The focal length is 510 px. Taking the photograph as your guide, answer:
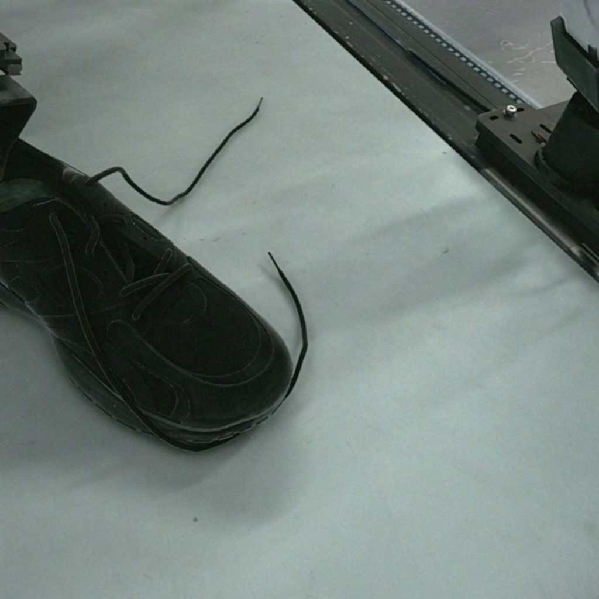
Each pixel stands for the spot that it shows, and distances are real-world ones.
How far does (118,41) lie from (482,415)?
0.577 metres

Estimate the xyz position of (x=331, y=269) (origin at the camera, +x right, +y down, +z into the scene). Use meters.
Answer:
(0.027, -0.025, 0.420)

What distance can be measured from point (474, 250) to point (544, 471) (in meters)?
0.190

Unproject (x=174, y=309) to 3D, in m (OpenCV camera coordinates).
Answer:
(-0.073, 0.006, 0.299)

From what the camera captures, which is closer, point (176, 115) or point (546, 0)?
point (176, 115)

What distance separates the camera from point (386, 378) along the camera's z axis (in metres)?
0.363

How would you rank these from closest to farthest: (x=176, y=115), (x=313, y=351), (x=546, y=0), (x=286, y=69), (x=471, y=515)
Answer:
(x=471, y=515) → (x=313, y=351) → (x=176, y=115) → (x=286, y=69) → (x=546, y=0)

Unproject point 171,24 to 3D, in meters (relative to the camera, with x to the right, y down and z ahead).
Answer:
(-0.161, -0.345, 0.641)

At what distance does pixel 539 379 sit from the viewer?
370 millimetres

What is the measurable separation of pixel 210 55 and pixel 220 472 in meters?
0.492

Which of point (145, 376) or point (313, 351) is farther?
point (313, 351)

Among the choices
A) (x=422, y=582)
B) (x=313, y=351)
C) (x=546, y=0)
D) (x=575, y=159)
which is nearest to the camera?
(x=422, y=582)

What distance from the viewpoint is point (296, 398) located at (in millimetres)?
349

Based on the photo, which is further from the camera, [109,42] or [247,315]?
[109,42]

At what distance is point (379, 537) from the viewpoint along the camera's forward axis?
300 mm

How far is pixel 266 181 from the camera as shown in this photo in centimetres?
47.8

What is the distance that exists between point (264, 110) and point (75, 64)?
0.741 ft

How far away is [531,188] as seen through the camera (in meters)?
0.485

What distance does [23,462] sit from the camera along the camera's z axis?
1.025ft

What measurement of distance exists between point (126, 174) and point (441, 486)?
294 millimetres

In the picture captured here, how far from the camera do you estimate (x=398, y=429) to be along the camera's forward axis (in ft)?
1.118

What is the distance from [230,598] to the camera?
0.908 ft

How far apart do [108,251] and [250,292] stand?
0.128m
